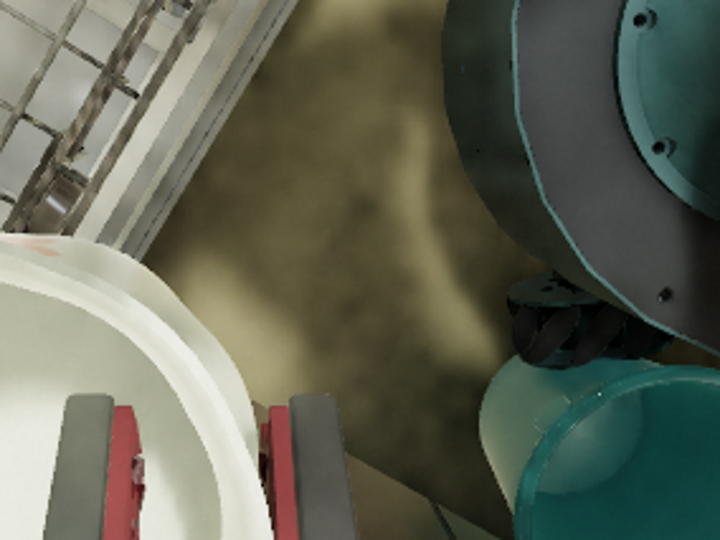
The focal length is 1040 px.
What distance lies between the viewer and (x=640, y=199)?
766mm

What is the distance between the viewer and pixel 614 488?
1.064m

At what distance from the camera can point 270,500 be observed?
107 mm

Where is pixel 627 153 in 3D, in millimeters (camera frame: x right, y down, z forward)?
(182, -80, 759)

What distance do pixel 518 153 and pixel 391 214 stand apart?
0.828 feet

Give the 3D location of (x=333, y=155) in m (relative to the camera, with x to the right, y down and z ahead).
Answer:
(-0.027, -0.107, 0.988)

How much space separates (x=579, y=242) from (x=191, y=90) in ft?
1.001

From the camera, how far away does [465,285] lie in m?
1.029

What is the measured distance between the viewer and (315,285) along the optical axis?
100.6cm

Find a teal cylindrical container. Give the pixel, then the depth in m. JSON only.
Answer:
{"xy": [632, 536], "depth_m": 0.992}

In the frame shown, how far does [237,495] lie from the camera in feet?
0.330

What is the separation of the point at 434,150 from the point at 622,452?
35.7 cm

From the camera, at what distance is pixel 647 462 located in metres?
1.053

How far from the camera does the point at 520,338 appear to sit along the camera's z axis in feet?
3.156
